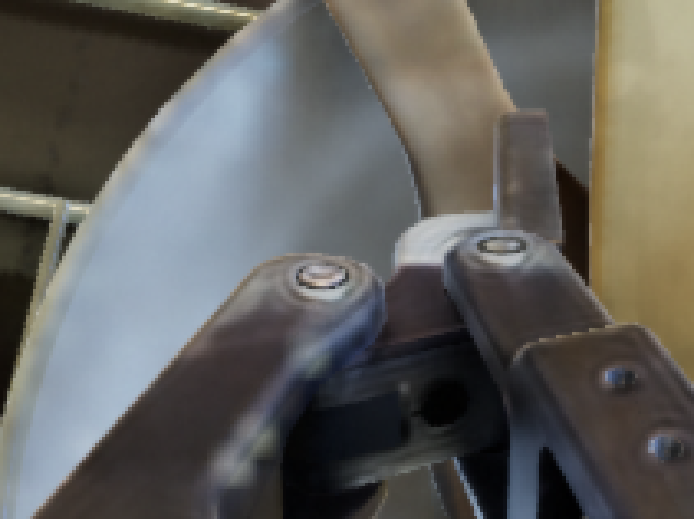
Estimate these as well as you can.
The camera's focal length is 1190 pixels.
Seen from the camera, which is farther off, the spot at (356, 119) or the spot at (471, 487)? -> the spot at (356, 119)
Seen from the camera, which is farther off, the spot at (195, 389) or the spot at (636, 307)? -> the spot at (636, 307)
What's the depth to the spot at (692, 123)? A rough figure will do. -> around 7 inches
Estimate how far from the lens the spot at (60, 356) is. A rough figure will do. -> around 7 inches
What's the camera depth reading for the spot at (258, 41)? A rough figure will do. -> around 7 inches
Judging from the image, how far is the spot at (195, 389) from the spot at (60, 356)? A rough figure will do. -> around 3 inches
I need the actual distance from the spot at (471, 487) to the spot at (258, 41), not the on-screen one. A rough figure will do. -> around 3 inches
